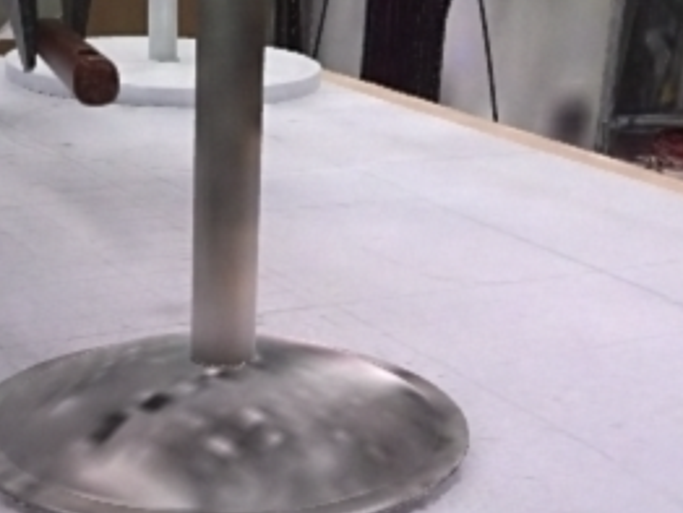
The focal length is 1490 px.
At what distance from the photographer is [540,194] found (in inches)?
28.87

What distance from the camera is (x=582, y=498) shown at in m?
0.395

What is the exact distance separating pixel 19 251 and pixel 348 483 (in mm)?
254

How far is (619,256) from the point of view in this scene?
62.9cm

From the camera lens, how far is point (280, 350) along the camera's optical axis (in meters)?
0.429

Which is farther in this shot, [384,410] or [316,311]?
[316,311]

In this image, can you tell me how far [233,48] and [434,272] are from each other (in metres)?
0.222

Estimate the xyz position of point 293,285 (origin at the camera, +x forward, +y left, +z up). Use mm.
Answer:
(564, 18, -11)

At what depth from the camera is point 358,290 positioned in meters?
0.562

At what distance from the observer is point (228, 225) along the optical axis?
40.0cm

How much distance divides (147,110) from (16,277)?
351 mm

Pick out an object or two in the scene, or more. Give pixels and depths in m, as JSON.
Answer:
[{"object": "metal stand", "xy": [194, 467], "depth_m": 0.370}]

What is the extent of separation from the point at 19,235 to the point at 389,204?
7.00 inches

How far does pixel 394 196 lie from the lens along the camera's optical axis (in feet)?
2.337

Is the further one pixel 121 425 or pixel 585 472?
pixel 585 472

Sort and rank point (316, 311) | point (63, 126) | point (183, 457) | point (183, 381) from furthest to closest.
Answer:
point (63, 126) > point (316, 311) > point (183, 381) > point (183, 457)

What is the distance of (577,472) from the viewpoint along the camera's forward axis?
41.1 centimetres

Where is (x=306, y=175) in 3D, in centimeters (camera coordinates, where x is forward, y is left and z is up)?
(74.5, 1.8, 4.0)
